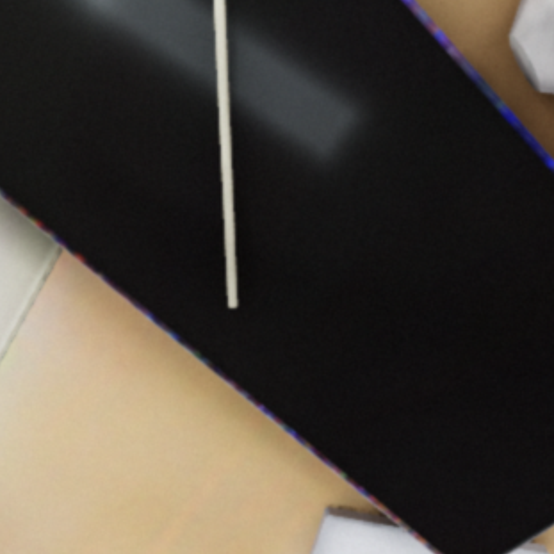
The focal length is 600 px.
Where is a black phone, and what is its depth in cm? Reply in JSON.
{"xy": [449, 419], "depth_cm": 12.4}
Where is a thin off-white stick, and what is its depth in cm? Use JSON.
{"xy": [219, 0], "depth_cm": 9.4}
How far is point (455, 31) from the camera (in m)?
0.109
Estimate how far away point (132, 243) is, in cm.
11.2
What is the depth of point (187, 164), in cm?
10.6
